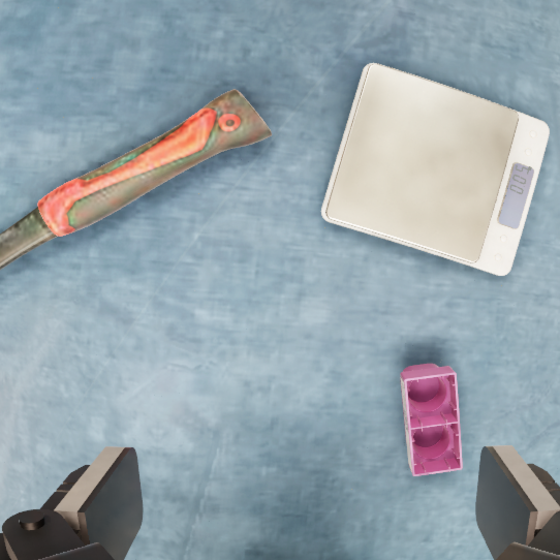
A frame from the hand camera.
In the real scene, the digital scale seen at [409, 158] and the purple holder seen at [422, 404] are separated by 155 mm, point to point.
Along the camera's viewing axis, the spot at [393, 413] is 384 mm out.
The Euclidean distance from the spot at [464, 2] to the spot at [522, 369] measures 245 mm.
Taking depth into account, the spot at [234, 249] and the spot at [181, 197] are 47 mm apart.
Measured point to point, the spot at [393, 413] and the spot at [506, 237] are 135 mm apart.
